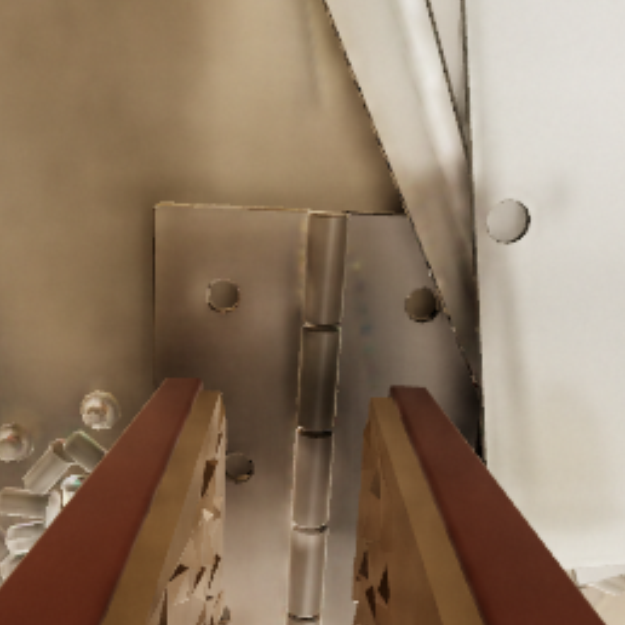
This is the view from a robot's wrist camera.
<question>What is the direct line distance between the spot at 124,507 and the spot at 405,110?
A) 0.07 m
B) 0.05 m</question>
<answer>B</answer>
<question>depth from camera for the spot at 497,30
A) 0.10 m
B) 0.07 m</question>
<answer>B</answer>
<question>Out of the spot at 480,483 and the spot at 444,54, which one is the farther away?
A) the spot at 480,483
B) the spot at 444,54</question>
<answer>B</answer>
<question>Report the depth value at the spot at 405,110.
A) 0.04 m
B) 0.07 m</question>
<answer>B</answer>
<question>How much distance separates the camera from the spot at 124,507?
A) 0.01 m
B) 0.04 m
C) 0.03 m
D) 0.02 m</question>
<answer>B</answer>
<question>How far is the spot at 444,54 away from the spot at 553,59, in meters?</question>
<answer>0.01 m</answer>
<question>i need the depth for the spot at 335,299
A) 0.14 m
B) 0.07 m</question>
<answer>B</answer>
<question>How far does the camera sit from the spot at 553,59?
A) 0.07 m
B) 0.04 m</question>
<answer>A</answer>
